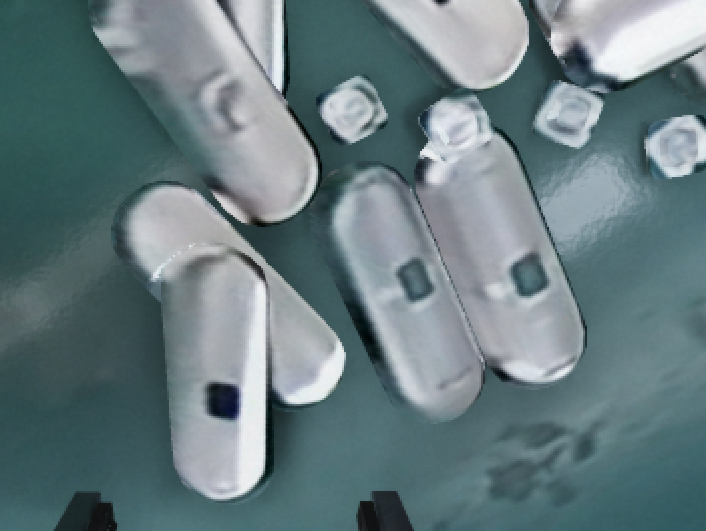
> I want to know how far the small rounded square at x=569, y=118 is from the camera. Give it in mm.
106
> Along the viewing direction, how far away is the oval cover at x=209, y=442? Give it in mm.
109
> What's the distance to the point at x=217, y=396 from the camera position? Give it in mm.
105
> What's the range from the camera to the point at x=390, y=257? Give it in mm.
106
